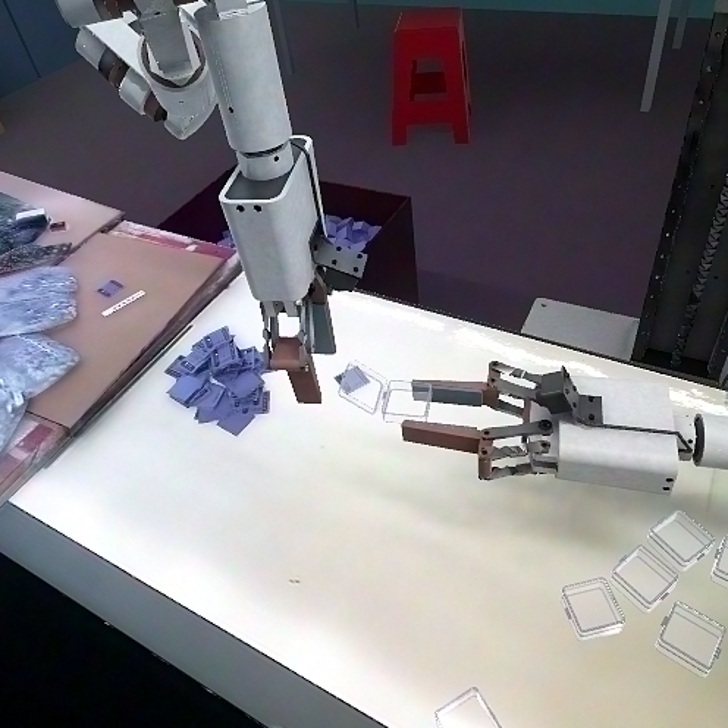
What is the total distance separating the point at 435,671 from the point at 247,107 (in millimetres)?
432

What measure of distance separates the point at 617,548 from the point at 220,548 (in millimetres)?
355

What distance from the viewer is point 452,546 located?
1.889 ft

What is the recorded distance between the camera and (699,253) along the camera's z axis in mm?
952

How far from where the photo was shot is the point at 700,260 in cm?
95.9

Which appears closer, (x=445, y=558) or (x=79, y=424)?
(x=445, y=558)

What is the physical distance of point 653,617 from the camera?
1.692 feet

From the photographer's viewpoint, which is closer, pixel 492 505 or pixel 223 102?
pixel 223 102

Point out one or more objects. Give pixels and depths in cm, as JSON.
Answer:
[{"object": "clear plastic box", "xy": [586, 617], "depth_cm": 50.2}, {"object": "brown cardboard sheet", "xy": [146, 267], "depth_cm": 89.8}]

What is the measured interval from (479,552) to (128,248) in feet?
2.219

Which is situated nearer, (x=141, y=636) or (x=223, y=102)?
(x=223, y=102)

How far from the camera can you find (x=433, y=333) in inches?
30.15

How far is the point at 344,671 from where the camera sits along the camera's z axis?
1.690ft

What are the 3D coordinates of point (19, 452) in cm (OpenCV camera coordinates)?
(-37.2, 9.5, 69.1)

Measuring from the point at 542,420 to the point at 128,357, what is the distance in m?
0.509

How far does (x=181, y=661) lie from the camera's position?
536mm

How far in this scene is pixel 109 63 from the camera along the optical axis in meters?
0.597

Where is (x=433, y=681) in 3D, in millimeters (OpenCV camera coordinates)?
(54, 243, 502)
